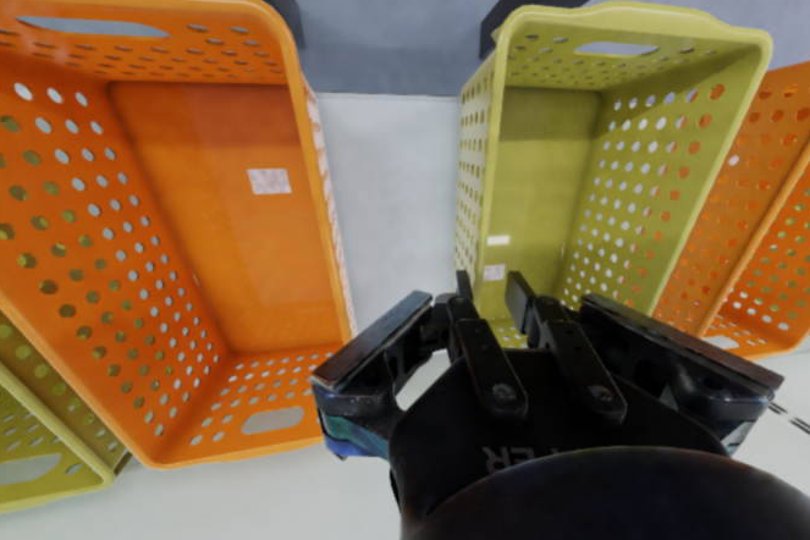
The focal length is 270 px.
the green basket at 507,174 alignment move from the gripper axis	Right: 4 cm; up: 6 cm
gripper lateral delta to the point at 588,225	Right: 13 cm
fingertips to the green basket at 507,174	15 cm
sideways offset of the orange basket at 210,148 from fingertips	Left: 21 cm
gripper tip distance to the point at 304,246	19 cm
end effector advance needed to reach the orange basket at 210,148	8 cm
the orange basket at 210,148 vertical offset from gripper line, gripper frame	Up: 8 cm
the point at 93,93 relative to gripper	Left: 26 cm; up: 11 cm; forward: 6 cm
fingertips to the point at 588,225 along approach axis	13 cm
